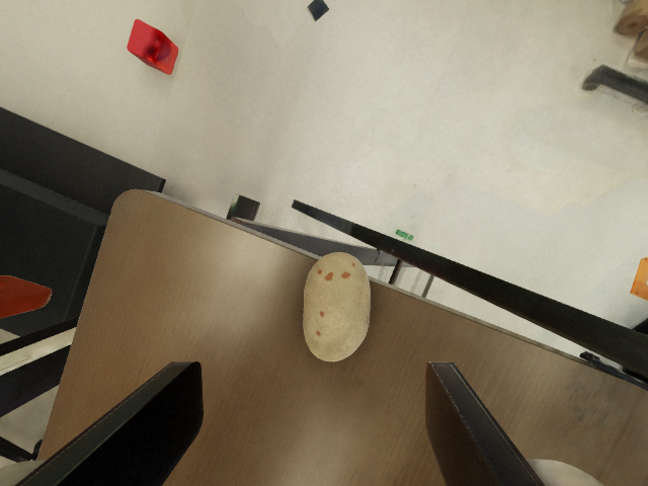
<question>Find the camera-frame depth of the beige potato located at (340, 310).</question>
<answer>4.9 inches</answer>
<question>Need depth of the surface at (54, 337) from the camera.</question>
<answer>10.9 inches</answer>
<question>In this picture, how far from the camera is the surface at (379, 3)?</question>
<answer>30.6 inches</answer>
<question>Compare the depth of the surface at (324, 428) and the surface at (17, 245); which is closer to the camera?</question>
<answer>the surface at (324, 428)</answer>
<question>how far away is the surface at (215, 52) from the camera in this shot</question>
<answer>33.8 inches</answer>
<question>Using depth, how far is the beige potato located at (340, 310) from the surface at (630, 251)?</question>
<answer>48.9 inches</answer>
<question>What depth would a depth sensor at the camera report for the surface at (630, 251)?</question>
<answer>29.3 inches</answer>
